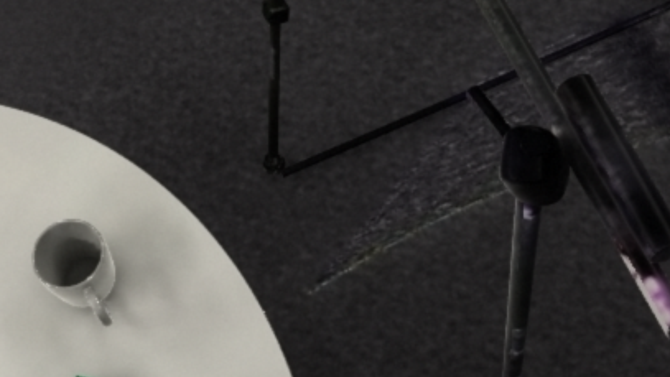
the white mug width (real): 0.11 m
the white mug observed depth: 1.70 m
